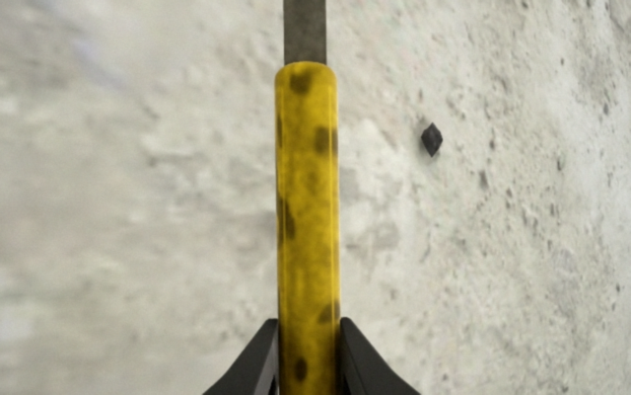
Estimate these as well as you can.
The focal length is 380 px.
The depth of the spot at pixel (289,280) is 3.9 in.
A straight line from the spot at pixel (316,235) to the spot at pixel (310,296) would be 0.6 in long.
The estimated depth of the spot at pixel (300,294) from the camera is 3.9 in.
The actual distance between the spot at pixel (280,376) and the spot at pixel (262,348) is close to 0.9 in.
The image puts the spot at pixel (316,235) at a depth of 3.9 in.
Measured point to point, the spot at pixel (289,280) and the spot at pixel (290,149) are 1.4 in apart.
